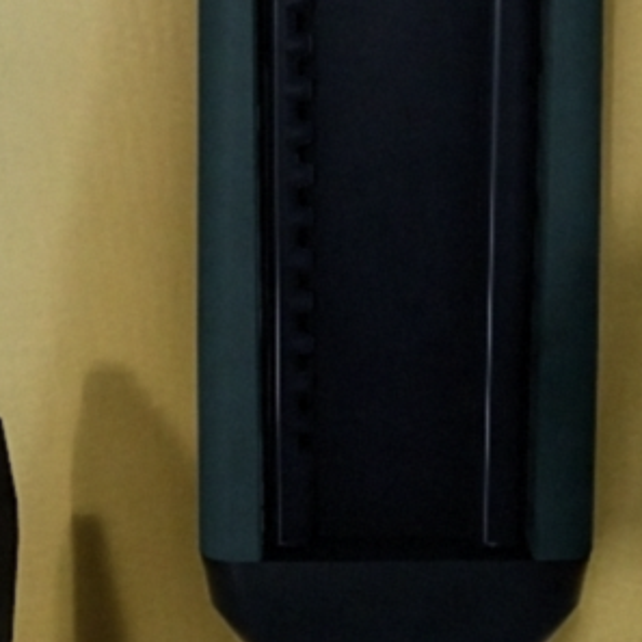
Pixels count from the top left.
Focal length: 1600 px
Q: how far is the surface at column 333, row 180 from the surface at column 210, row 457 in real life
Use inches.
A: Best guess: 1 inch.
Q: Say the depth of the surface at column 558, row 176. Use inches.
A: Roughly 5 inches from the viewpoint.
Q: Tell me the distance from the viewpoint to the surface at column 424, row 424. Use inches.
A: It's about 6 inches away.
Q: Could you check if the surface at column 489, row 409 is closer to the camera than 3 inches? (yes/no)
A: no
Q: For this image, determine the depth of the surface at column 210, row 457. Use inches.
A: Its depth is about 5 inches.
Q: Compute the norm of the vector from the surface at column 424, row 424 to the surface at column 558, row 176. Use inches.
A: Roughly 1 inch.
